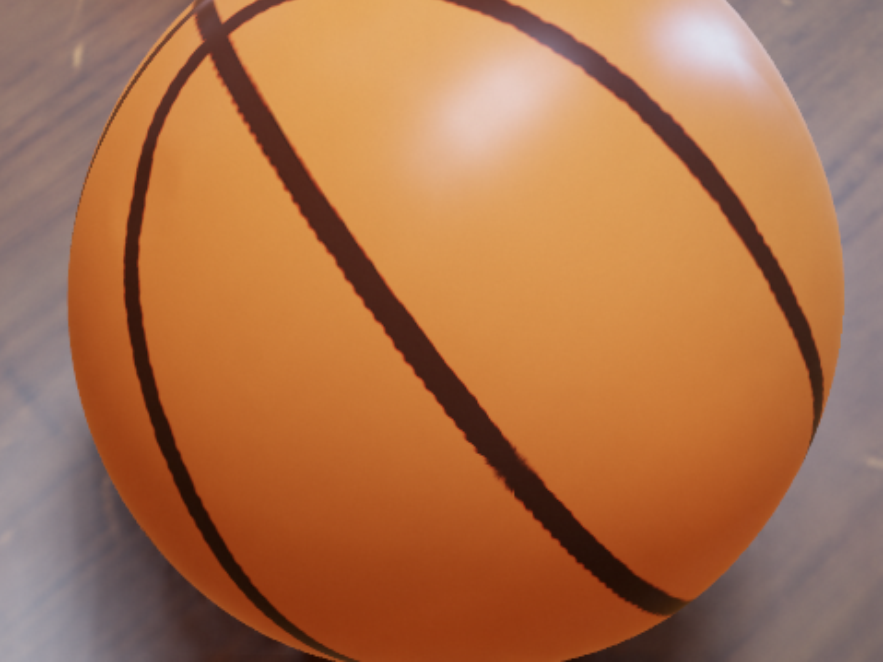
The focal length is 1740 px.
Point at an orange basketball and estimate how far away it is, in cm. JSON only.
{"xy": [419, 366], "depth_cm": 21.2}
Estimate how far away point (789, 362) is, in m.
0.230
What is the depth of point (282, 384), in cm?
21.8
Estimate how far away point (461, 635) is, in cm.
23.2
